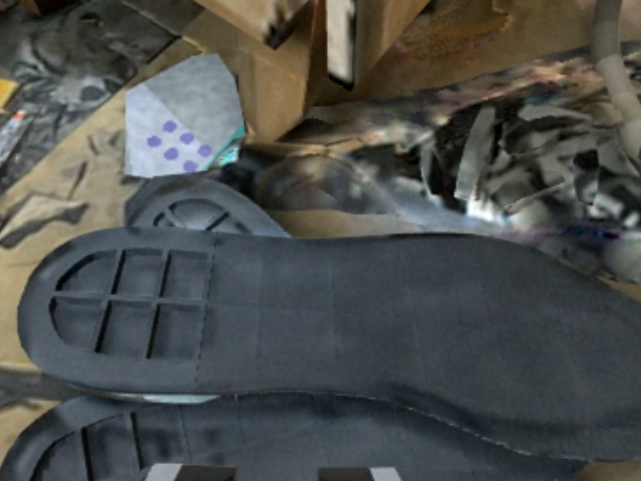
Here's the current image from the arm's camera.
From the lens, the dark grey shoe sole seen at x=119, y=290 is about 17.9cm away.
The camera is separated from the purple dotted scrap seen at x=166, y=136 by 26.1cm.
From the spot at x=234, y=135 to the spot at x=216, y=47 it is 8.2cm.
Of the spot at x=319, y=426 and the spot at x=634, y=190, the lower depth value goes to the spot at x=319, y=426.
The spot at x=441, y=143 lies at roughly 26.3cm from the camera.
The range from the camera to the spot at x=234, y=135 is 26.4cm.
